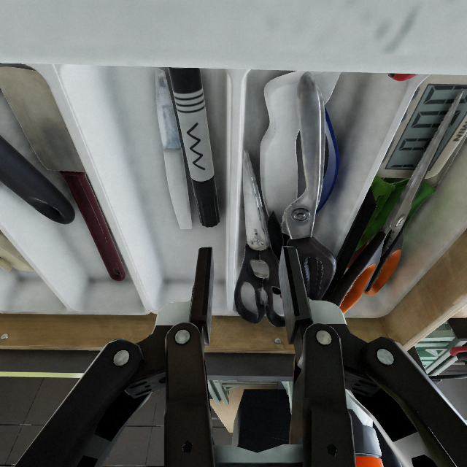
Query: If the end effector travels 0.2 m straight along where it's pointed, does it stop short of the black handled scissors @ x=303, y=214? True or false?
Result: false
Query: Is 0.3 m more than the distance from the fingertips to the white handled paring knife @ x=167, y=126? True or false?
Result: true
Query: fingertips—the black-and-white marker @ x=187, y=80 distance? No need to be exact.
Result: Around 0.12 m, I'd say.
Query: Is 0.39 m more than the distance from the fingertips to the dark handled turner @ x=19, y=175? True or false?
Result: true
